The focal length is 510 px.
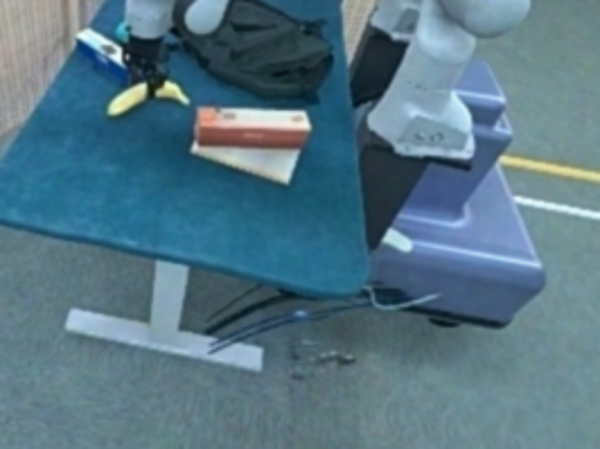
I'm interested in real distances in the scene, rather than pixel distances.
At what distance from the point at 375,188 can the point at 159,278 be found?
1.843 feet

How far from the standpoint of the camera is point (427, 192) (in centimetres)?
156.6

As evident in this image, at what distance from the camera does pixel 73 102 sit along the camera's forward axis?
1035mm

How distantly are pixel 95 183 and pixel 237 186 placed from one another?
28.0 centimetres

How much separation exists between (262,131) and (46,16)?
122.0 cm

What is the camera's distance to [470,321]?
1705 millimetres

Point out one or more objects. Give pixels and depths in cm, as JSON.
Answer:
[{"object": "black backpack", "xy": [251, 41], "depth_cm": 126.7}, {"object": "biscuit box", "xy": [253, 122], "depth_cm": 101.8}]

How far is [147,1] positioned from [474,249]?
1.091 m

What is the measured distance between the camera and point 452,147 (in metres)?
1.210

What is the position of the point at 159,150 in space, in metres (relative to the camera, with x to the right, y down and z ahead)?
(-0.299, -0.160, 1.010)

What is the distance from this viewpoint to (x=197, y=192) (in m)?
0.963

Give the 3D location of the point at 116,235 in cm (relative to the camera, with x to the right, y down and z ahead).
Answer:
(-32.8, 1.8, 84.5)

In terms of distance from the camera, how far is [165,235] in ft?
2.877

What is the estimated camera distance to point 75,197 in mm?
871

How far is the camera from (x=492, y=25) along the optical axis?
929 millimetres
